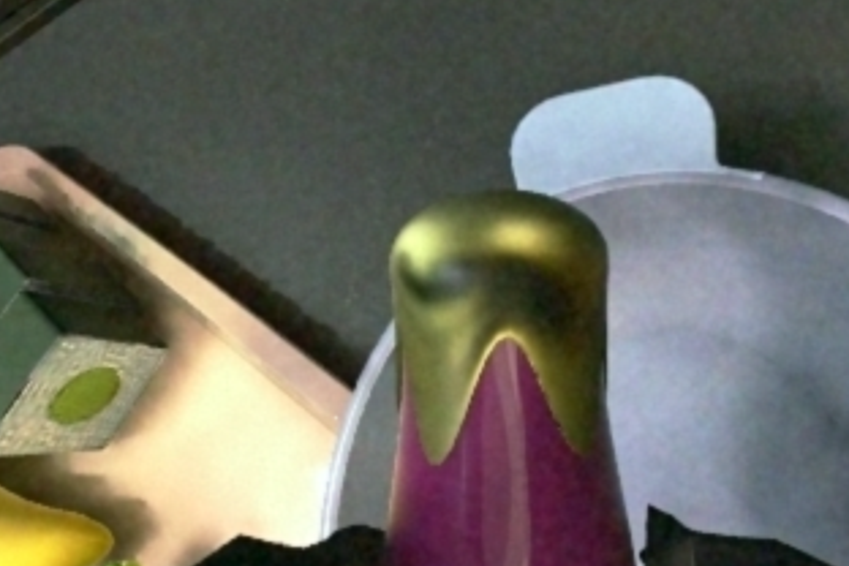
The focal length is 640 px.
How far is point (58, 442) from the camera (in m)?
0.173
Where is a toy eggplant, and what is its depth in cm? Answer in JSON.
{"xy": [504, 319], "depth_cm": 5.9}
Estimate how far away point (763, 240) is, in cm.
12.3
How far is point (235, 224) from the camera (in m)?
0.200
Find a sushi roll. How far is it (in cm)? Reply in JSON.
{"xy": [61, 346], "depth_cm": 15.9}
